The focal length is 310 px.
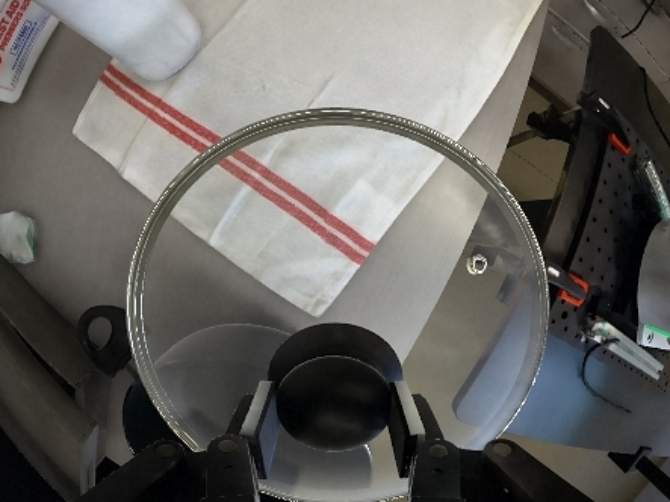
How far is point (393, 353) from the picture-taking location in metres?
0.124

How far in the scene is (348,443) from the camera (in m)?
0.102

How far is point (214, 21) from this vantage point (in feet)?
0.859

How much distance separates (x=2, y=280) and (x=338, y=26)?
0.568m

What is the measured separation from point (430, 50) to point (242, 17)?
0.209 meters

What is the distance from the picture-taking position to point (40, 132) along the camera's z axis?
275mm

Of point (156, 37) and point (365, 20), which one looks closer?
point (156, 37)

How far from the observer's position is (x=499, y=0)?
9.98 inches

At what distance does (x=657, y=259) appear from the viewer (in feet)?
0.665

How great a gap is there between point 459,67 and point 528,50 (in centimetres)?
11.4

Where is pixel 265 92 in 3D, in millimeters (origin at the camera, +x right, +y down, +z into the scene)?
(-70, -158, 274)

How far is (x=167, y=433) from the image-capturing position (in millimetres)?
285

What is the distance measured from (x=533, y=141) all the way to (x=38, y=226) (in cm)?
161.0

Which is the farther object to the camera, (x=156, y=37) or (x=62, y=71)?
(x=62, y=71)

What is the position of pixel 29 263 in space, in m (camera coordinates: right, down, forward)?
(-0.464, 0.018, 0.299)

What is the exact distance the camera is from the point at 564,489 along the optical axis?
0.140 ft

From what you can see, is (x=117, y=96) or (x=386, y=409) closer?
(x=386, y=409)
